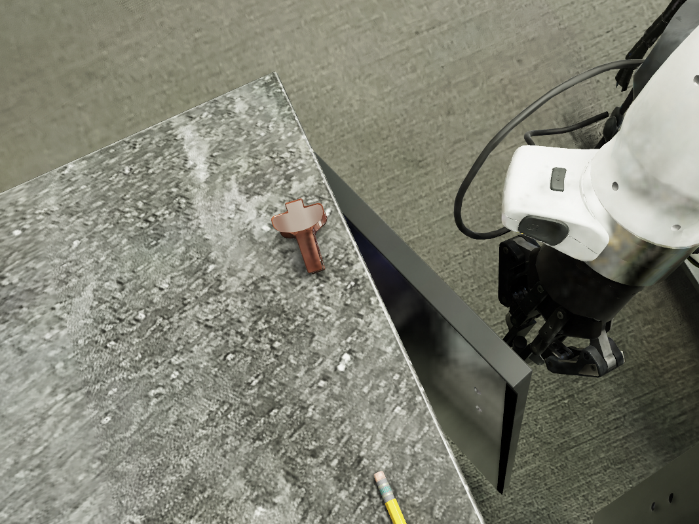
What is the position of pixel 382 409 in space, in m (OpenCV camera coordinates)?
(0.023, 0.100, 0.535)

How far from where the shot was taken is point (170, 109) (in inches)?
68.24

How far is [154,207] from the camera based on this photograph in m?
0.624

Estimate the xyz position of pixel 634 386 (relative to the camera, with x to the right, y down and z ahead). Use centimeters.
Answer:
(49.0, 21.3, 135.2)

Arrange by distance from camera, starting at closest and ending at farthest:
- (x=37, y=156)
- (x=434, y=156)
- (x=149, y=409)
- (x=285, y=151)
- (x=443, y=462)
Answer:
(x=443, y=462) → (x=149, y=409) → (x=285, y=151) → (x=434, y=156) → (x=37, y=156)

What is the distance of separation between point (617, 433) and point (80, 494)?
3.335 ft

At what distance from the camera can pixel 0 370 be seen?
1.944ft

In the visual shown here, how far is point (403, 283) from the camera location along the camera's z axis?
629 mm

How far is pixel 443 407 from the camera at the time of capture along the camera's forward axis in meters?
1.023

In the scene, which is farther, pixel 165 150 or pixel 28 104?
pixel 28 104

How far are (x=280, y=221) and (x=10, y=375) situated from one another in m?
0.236

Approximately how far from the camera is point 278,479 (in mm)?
528

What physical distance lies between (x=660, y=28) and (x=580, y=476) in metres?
0.913

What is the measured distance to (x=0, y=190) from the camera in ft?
5.660

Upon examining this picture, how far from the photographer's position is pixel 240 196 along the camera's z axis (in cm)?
61.6

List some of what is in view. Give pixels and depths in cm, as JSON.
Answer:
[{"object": "dark red staple remover", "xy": [313, 219], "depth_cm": 55.5}, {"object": "yellow pencil", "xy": [395, 513], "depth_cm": 50.1}]

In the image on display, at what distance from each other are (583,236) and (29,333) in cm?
41.1

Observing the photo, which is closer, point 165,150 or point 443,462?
point 443,462
